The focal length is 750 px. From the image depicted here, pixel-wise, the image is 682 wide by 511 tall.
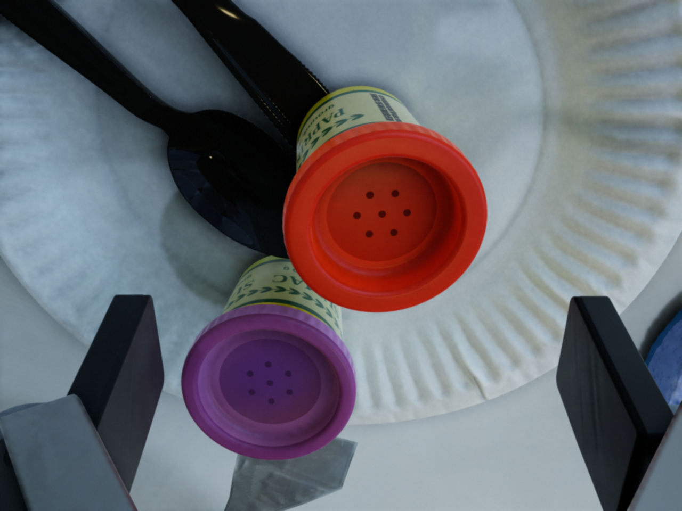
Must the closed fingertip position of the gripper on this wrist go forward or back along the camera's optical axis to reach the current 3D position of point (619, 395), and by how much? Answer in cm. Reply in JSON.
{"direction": "back", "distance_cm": 4.0}

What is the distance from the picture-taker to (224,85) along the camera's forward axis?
23.1 cm

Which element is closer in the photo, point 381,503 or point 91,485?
point 91,485

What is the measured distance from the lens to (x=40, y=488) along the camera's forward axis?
0.287 ft

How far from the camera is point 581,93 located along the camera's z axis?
8.59 inches

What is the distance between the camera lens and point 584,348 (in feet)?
0.435

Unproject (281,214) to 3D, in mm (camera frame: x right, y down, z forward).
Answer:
(-20, -13, 246)

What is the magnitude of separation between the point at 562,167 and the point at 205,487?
20.6 cm

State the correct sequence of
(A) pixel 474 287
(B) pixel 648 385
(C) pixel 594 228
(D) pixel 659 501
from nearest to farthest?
1. (D) pixel 659 501
2. (B) pixel 648 385
3. (C) pixel 594 228
4. (A) pixel 474 287

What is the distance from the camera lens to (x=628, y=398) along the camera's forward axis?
4.52 inches

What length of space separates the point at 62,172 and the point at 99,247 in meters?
0.028

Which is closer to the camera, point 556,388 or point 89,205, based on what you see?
point 89,205

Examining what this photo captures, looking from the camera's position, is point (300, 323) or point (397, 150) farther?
point (300, 323)

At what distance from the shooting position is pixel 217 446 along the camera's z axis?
31.5cm

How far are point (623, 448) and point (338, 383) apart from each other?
0.363 feet

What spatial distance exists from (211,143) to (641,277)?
0.143m

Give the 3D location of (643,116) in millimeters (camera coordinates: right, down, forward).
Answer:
(86, -39, 212)

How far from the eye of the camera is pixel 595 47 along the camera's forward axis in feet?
0.685

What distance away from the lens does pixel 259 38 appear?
0.699 feet

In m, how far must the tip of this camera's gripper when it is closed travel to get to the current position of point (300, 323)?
0.054

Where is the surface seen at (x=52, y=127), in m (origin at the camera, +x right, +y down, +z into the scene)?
(-0.091, -0.040, 0.235)

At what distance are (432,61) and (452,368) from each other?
110 millimetres

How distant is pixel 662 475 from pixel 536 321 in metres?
0.168

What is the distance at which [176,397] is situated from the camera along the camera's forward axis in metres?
0.302

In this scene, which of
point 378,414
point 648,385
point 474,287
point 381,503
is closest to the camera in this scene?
point 648,385

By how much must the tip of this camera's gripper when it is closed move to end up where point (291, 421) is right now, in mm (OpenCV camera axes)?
(-19, 39, 71)

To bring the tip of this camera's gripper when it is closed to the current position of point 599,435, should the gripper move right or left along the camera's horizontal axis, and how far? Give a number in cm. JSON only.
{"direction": "right", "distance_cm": 3.9}
